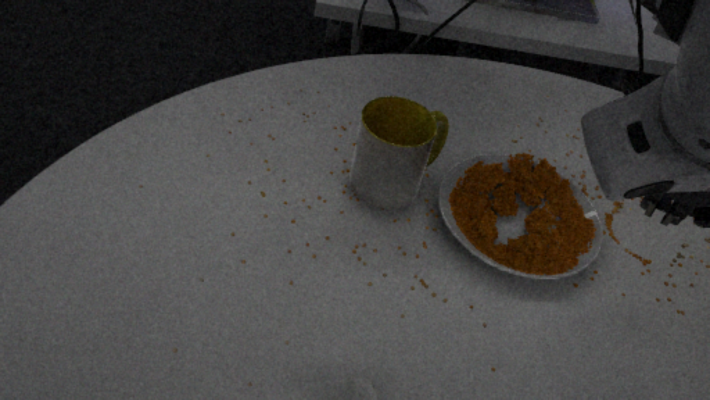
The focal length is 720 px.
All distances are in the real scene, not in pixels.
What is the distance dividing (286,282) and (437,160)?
0.27 meters

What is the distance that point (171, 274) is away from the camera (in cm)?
69.7

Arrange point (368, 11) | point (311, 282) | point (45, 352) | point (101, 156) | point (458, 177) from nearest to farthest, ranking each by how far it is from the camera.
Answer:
1. point (45, 352)
2. point (311, 282)
3. point (101, 156)
4. point (458, 177)
5. point (368, 11)

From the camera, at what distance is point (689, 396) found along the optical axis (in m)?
0.70

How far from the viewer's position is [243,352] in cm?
65.0

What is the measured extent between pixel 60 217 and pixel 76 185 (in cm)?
4.6

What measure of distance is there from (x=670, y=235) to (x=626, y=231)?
0.06 meters

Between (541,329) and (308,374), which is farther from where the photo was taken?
(541,329)

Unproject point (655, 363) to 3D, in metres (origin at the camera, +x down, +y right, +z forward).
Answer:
(0.162, 0.298, 0.719)

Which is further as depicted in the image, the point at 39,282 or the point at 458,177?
the point at 458,177

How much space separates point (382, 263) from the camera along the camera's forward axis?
2.462 feet

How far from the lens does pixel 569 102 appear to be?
3.327 feet

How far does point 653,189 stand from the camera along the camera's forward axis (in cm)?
48.7

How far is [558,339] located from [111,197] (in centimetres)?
47.7

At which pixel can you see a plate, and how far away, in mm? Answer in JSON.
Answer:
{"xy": [459, 170], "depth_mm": 848}

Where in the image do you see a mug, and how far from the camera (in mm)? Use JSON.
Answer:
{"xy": [387, 185], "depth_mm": 773}

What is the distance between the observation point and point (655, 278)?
31.53 inches

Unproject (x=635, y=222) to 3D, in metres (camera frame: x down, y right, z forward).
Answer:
(0.027, 0.334, 0.860)

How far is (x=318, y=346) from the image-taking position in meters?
0.67
